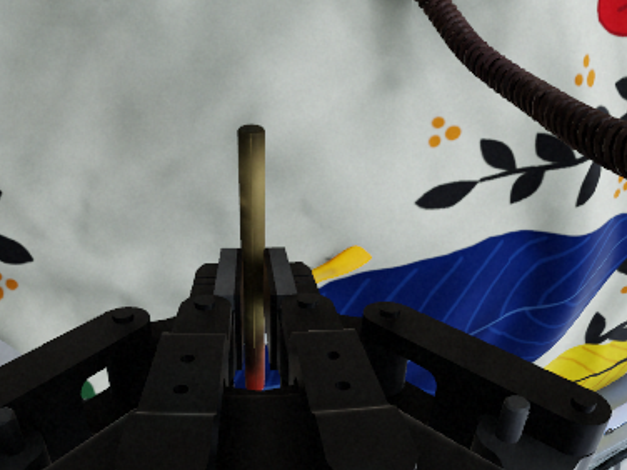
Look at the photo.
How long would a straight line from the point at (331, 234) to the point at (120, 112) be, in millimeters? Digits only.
133
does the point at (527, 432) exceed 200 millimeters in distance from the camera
no
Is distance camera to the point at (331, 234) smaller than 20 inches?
yes
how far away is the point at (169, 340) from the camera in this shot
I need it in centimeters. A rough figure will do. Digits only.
9
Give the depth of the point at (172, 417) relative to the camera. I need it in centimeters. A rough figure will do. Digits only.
6
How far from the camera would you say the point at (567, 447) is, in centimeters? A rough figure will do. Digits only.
8
